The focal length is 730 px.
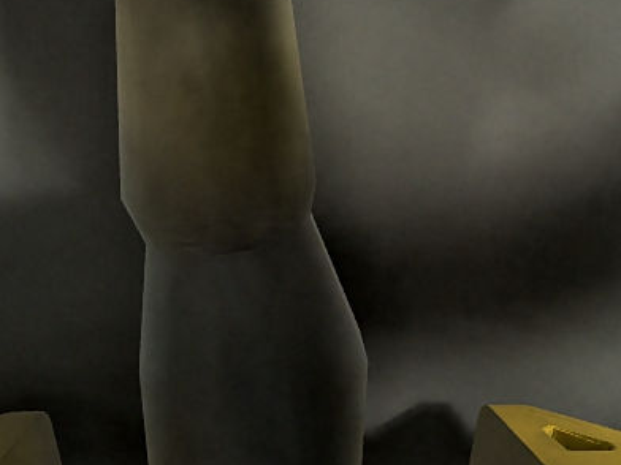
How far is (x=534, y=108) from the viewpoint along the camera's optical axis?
8.5cm

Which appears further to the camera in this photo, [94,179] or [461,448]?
[461,448]

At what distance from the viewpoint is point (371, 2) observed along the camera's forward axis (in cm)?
7.8

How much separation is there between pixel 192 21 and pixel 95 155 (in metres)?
0.03

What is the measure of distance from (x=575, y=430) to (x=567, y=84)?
0.124 feet

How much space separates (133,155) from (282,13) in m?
0.02

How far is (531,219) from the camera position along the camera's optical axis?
91 mm

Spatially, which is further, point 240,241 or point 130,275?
point 130,275

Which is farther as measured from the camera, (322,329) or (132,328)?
(132,328)

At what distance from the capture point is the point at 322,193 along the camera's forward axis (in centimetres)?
8.7

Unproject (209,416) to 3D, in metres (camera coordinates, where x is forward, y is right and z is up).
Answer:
(0.070, -0.010, -0.018)

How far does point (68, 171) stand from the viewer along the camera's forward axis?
0.08 metres

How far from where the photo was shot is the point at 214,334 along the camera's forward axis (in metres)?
0.07

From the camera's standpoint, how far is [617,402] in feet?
0.34

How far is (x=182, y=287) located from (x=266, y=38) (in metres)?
0.03

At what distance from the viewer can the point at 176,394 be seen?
0.233ft

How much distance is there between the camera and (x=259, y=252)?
6.9 centimetres

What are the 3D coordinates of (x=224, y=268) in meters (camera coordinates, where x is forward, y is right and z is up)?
(0.069, -0.008, -0.003)

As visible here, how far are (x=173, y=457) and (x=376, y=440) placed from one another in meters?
0.04

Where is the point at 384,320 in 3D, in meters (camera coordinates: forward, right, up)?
(0.096, 0.009, -0.011)
